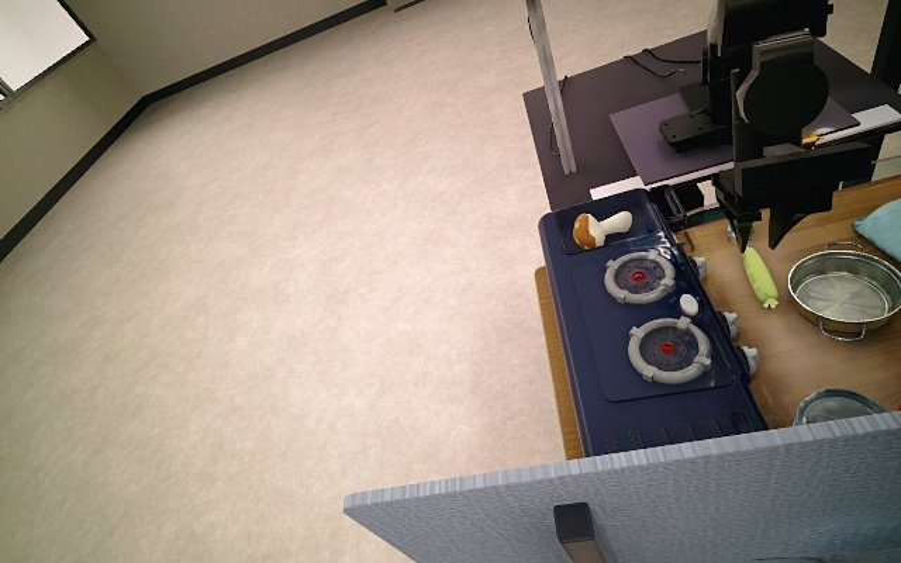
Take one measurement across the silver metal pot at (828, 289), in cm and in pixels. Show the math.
Actual size ≈ 10.1 cm
Edge pixels: (810, 323), (876, 257)
Size in pixels = sqrt((876 - 810)^2 + (323 - 257)^2) = 93 px
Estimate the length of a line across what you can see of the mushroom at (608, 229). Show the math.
Actual size ≈ 8.0 cm
Edge pixels: (573, 232), (629, 228)
Size in pixels = sqrt((629 - 573)^2 + (232 - 228)^2) = 56 px
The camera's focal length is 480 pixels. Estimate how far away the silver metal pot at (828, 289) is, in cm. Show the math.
Depth = focal length * actual size / size in pixels = 480 * 10.1 / 93 = 52.1 cm
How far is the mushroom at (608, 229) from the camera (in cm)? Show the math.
Depth = focal length * actual size / size in pixels = 480 * 8.0 / 56 = 68.6 cm
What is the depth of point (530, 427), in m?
1.300
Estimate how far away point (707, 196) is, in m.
1.628
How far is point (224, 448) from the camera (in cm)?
163.3
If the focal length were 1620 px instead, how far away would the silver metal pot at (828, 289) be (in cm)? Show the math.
Depth = focal length * actual size / size in pixels = 1620 * 10.1 / 93 = 175.9 cm
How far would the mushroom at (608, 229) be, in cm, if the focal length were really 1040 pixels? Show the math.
Depth = focal length * actual size / size in pixels = 1040 * 8.0 / 56 = 148.6 cm
